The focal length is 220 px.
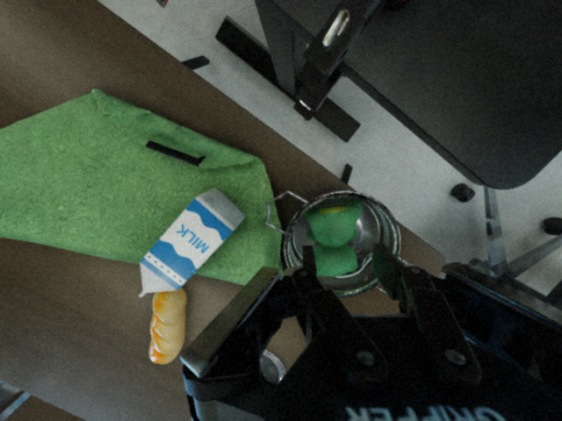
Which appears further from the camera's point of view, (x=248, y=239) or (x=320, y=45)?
(x=248, y=239)

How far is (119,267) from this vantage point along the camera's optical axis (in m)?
0.240

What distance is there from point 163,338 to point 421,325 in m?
0.247

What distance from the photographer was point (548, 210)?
2.879ft

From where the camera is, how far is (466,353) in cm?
6.2

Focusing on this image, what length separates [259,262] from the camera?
205mm

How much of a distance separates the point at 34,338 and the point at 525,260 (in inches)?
50.95

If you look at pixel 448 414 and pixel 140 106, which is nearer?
pixel 448 414

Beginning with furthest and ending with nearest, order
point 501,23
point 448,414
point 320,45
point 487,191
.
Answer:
point 487,191 > point 501,23 > point 320,45 > point 448,414

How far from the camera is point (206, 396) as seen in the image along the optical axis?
2.64 inches

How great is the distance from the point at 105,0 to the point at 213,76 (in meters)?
0.429

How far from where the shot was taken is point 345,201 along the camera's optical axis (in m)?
0.203

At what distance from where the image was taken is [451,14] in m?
0.143

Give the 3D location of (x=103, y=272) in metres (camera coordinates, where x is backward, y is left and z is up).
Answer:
(-0.243, 0.187, -0.065)

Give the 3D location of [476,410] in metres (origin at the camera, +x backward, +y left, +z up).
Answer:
(-0.054, -0.049, -0.050)

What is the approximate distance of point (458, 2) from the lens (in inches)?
5.54

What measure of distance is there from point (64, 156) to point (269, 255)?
20.6cm
